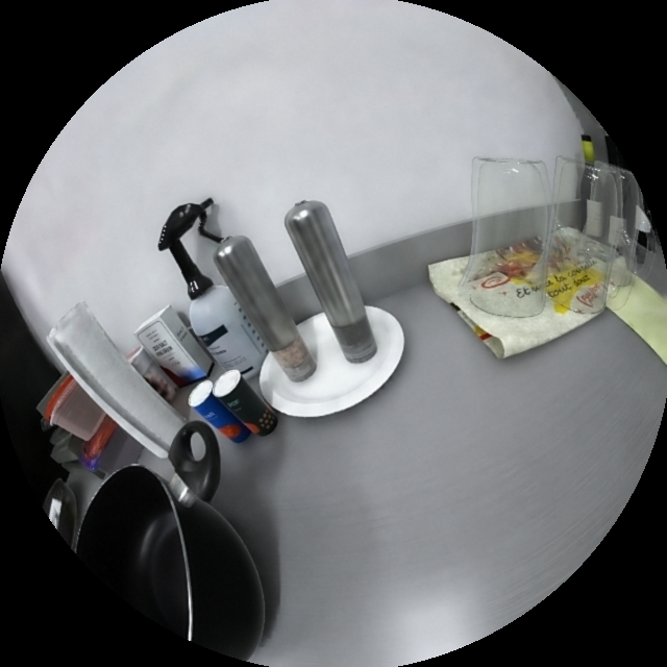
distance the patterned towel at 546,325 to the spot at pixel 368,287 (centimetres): 30.7
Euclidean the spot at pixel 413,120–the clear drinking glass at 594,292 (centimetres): 39.2
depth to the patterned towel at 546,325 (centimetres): 22.5
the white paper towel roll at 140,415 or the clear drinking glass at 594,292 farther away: white paper towel roll
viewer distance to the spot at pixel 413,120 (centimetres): 26.2
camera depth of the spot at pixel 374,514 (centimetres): 16.2
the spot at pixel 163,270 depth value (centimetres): 36.5
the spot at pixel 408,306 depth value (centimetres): 38.5
